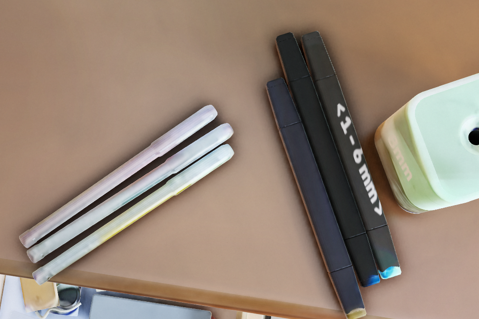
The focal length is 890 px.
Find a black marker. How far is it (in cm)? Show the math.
Pixel: (320, 132)
Endpoints: (282, 34), (343, 207)
Span in pixels = sqrt((343 - 282)^2 + (207 - 34)^2) = 183 px
Physical span ≈ 11.4 cm
Distance from the camera = focal length * physical span / span in pixels = 890 * 11.4 / 183 = 55.4 cm
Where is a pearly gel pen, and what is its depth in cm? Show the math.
Pixel: (192, 154)
Endpoints: (29, 257), (231, 127)
Span in pixels = sqrt((231 - 29)^2 + (257 - 127)^2) = 240 px
Physical span ≈ 14.7 cm
Distance from the camera = focal length * physical span / span in pixels = 890 * 14.7 / 240 = 54.5 cm
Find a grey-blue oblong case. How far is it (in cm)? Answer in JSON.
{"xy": [119, 315], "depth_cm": 78.0}
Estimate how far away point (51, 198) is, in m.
0.559
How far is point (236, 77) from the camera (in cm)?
56.9
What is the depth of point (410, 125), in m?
0.464
